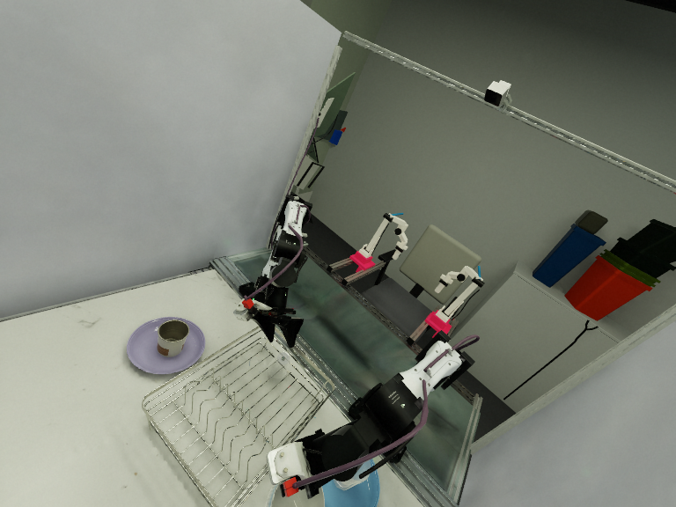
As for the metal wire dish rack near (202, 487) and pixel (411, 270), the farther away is pixel (411, 270).
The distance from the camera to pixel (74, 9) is 54 centimetres.
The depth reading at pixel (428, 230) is 206 centimetres.
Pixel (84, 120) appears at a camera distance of 64 centimetres.
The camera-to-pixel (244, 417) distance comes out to 77 centimetres.
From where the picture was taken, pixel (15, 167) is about 60 centimetres away.
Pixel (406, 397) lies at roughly 47 centimetres from the camera.
